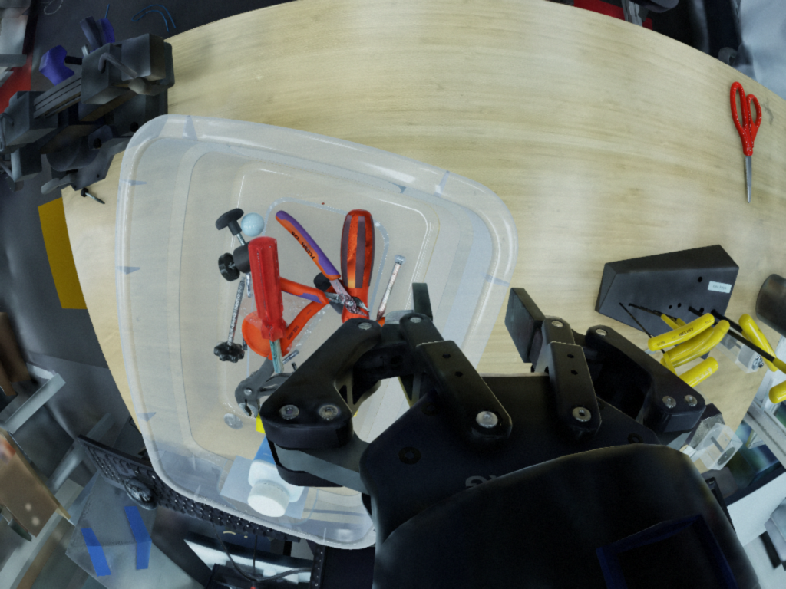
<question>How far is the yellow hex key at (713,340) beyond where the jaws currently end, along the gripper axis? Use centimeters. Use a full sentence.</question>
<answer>The approach depth from the fingertips to the yellow hex key at (713,340) is about 3.5 cm.</answer>
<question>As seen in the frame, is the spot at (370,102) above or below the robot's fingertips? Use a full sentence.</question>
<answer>The spot at (370,102) appears above the robot's fingertips in the frame.</answer>
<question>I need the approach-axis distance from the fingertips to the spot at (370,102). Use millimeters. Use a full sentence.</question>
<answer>The approach-axis offset between the TCP and the spot at (370,102) is 169 mm.</answer>
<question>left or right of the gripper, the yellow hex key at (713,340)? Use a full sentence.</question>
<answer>From the hand's current position, the yellow hex key at (713,340) is to the right.</answer>
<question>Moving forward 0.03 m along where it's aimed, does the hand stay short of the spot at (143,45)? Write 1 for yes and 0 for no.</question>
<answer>1</answer>
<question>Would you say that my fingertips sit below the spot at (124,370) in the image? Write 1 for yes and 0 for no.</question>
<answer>0.</answer>
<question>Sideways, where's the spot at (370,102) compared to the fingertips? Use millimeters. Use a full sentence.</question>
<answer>To line the gripper up with the spot at (370,102), it needs to move 66 mm to the left.</answer>
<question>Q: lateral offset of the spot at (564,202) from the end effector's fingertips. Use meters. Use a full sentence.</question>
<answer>I need to move sideways to line up with the spot at (564,202), and the move is 0.126 m to the right.</answer>
